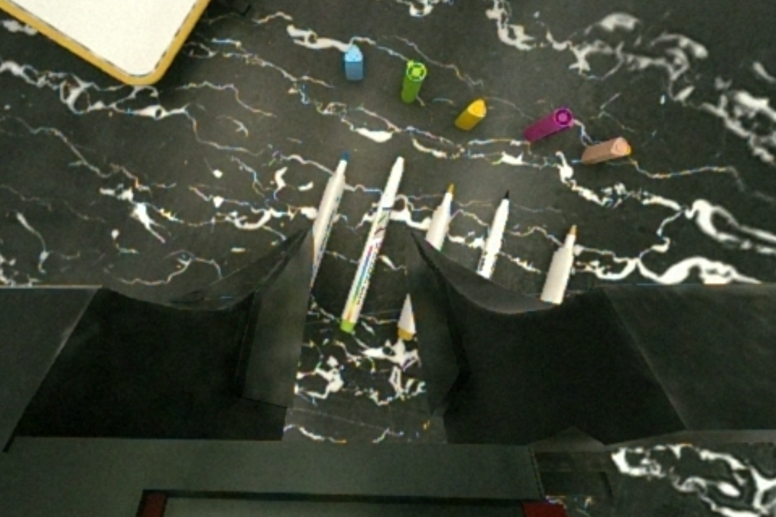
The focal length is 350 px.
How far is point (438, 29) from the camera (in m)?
0.259
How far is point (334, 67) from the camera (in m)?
0.261
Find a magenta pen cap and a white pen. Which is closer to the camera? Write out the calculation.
Magenta pen cap: at (561, 115), depth ≈ 21.2 cm
White pen: at (553, 289), depth ≈ 23.9 cm
Comparison: 21.2 < 23.9
Answer: magenta pen cap
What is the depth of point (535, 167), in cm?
25.2
